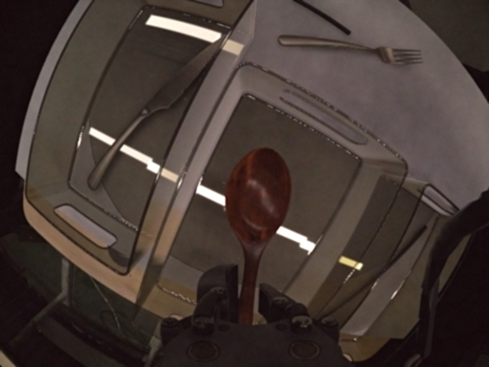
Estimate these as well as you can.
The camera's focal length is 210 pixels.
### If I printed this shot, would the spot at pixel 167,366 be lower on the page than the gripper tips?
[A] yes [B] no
A

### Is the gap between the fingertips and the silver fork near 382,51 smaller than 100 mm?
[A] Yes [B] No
B

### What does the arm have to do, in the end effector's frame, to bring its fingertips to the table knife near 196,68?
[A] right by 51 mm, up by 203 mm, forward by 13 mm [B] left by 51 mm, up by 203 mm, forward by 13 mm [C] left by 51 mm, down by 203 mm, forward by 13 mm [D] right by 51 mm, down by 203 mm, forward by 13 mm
B

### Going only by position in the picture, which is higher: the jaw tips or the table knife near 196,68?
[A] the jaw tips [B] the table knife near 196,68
B

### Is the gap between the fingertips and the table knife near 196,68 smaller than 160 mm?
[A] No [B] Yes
A

